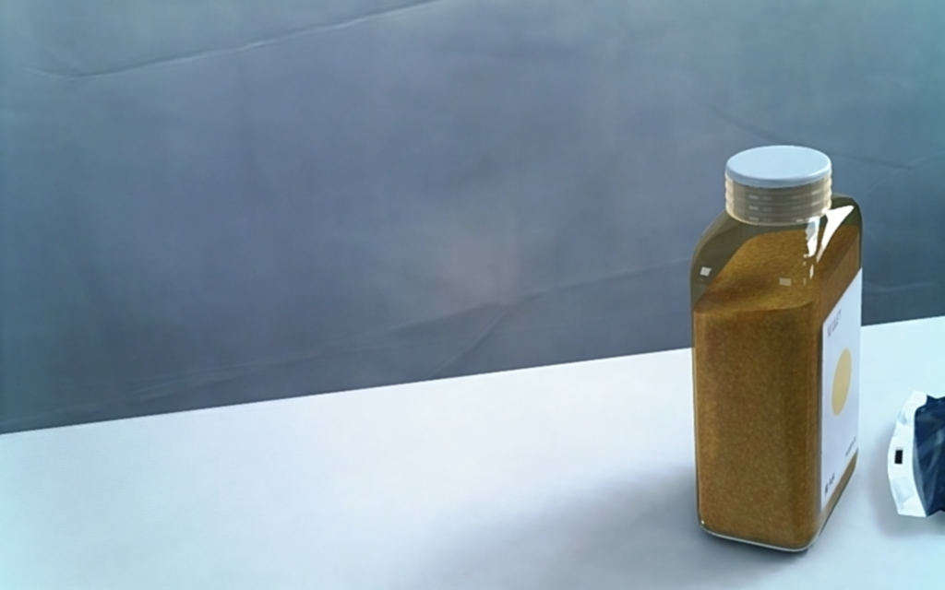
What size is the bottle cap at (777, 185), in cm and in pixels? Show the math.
Actual size ≈ 4.0 cm
Edge pixels: (725, 185), (830, 185)
Apparent size = 830 − 725 = 105 px
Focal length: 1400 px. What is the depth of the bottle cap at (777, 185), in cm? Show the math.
Depth = focal length × actual size / apparent size = 1400 × 4.0 / 105 = 53.3 cm
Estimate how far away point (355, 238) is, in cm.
106.2
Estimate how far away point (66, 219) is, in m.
1.02
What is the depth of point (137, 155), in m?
1.01
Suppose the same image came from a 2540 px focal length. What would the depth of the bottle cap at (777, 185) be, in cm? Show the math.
Depth = focal length × actual size / apparent size = 2540 × 4.0 / 105 = 96.8 cm
